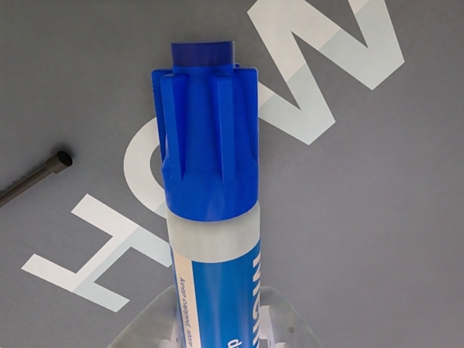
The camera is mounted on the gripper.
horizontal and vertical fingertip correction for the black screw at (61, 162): 4 cm left, then 3 cm up
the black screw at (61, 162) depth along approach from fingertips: 2 cm
